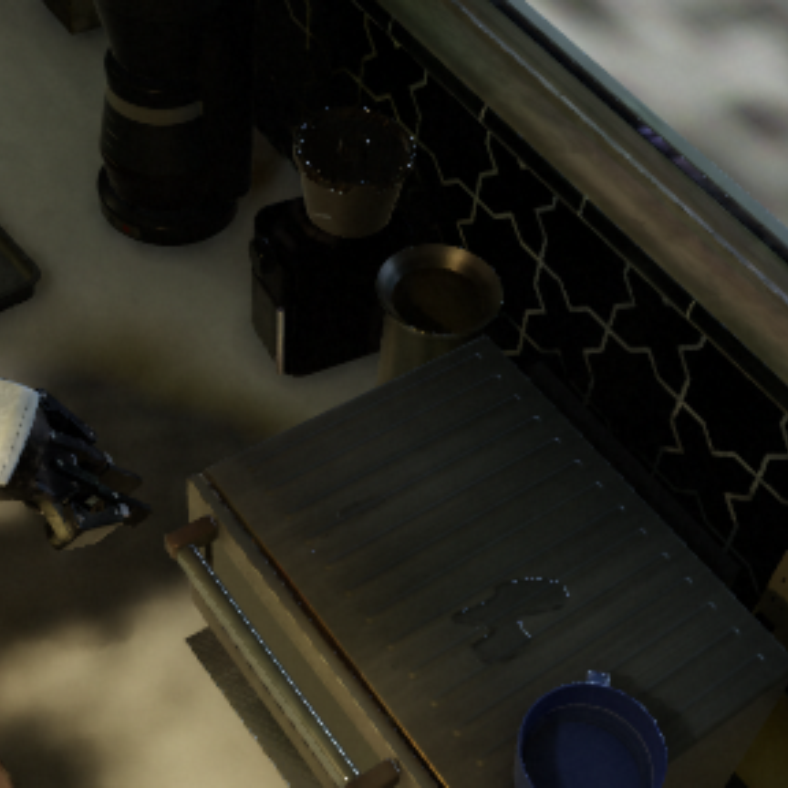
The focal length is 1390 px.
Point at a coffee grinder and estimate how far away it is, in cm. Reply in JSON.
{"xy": [335, 217], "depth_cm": 141.5}
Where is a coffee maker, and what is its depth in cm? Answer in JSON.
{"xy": [203, 77], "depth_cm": 151.5}
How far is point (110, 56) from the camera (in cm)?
152.3
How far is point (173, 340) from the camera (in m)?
1.558
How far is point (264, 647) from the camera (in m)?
1.061
